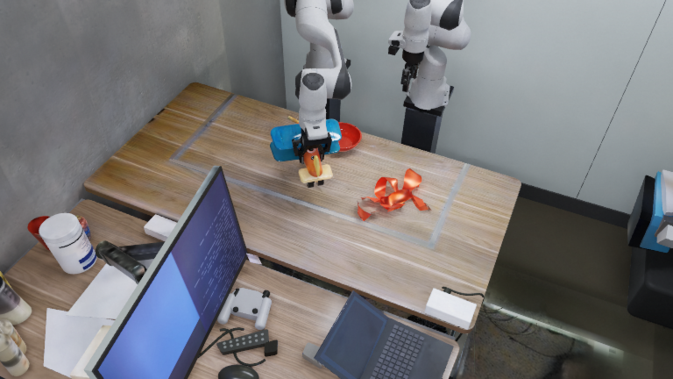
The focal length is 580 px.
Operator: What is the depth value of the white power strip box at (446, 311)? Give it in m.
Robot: 1.76
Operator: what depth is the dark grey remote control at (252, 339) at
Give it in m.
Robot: 1.74
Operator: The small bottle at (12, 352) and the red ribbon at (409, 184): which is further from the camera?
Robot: red ribbon
